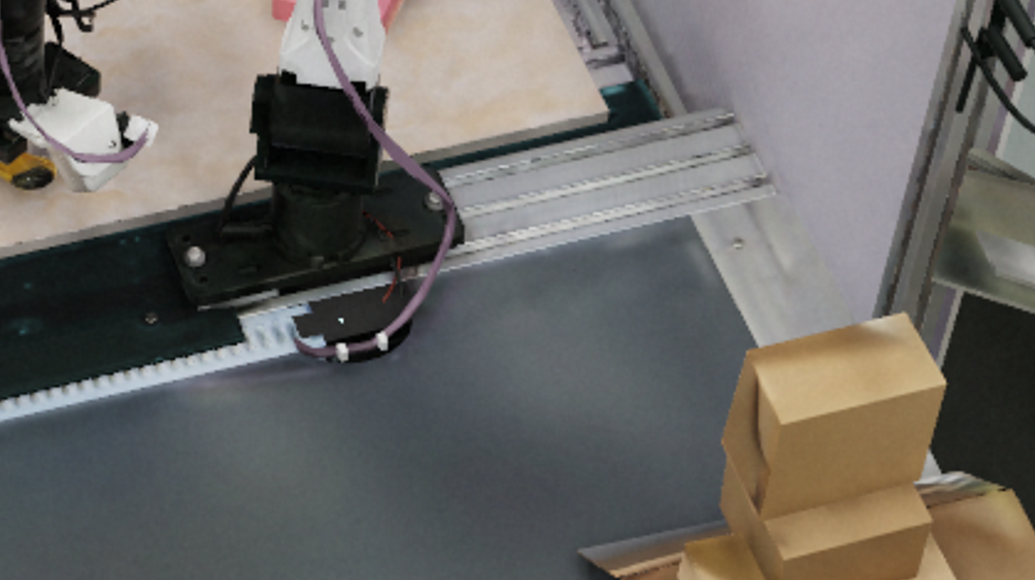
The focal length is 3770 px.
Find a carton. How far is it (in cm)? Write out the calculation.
Location: (873, 413)
Endpoints: (721, 444), (945, 386)
Apparent span = √((945 − 721)² + (444 − 386)²) = 231 px
Actual span ≈ 14.8 cm
Depth = focal length × actual span / apparent span = 3770 × 14.8 / 231 = 241.5 cm
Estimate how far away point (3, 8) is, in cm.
250.6
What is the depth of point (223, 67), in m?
2.729
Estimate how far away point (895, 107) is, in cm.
242.1
